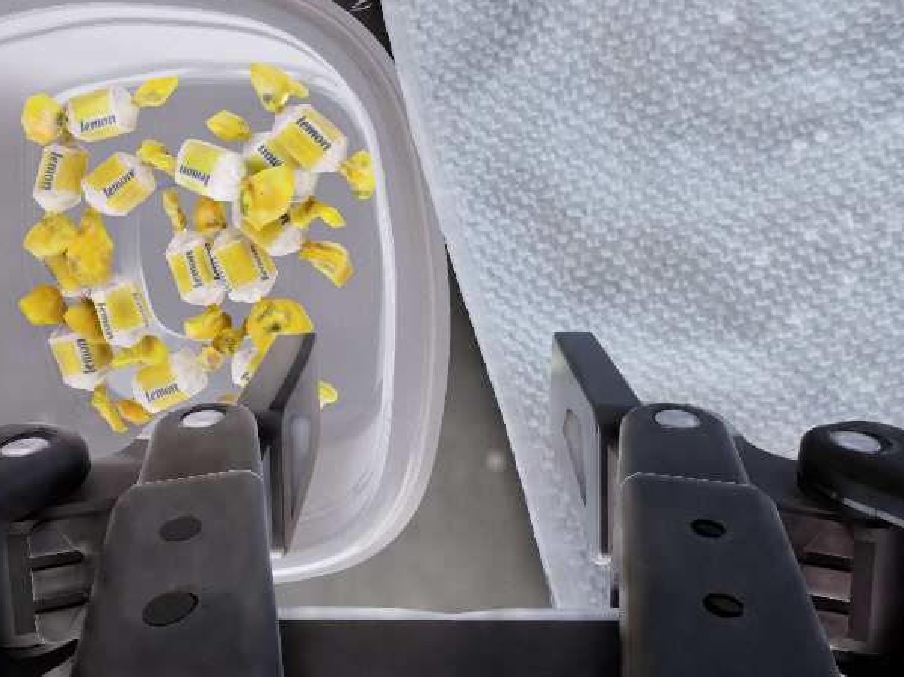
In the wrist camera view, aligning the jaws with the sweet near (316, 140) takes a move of 3.4 centimetres to the left and 3.9 centimetres up.
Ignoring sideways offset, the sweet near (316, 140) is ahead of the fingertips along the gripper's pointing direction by 9.8 centimetres.
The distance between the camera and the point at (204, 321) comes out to 24.2 centimetres.
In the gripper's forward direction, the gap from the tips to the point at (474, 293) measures 9.7 centimetres.
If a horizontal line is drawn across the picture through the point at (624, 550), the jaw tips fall above it.
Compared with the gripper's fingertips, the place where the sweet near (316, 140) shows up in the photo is higher.
